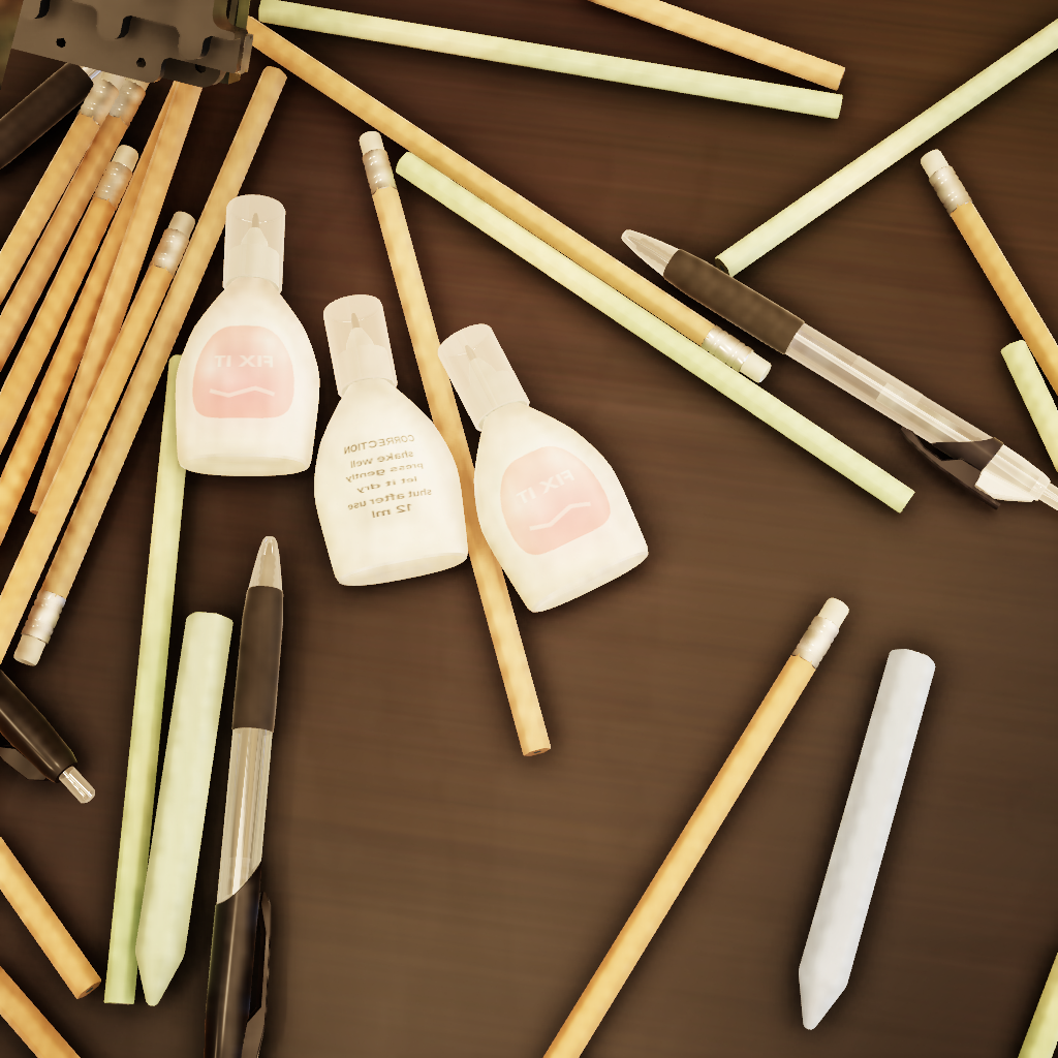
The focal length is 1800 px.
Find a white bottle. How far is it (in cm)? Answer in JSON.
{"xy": [407, 509], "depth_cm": 46.8}
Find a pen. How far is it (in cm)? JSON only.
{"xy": [726, 290], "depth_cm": 49.7}
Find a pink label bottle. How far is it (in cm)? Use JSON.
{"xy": [550, 498], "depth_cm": 46.9}
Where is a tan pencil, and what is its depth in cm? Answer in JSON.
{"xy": [92, 355], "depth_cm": 49.2}
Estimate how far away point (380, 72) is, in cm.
53.1
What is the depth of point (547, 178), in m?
0.521
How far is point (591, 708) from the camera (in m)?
0.473
